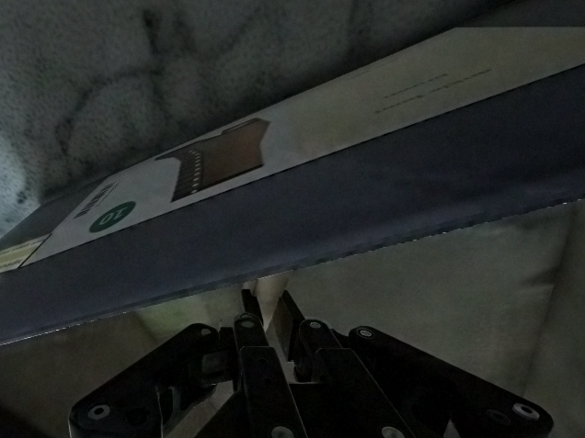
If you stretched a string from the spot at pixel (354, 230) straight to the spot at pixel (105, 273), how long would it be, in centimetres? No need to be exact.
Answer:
5
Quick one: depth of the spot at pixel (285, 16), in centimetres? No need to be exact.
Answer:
13
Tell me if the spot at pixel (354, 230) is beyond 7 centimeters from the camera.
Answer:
No
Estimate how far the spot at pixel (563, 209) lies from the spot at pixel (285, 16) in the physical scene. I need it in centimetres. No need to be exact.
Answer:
16
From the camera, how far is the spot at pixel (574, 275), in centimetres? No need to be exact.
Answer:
20
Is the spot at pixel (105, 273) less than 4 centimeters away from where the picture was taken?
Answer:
No
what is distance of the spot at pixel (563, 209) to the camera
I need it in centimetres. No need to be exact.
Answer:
19
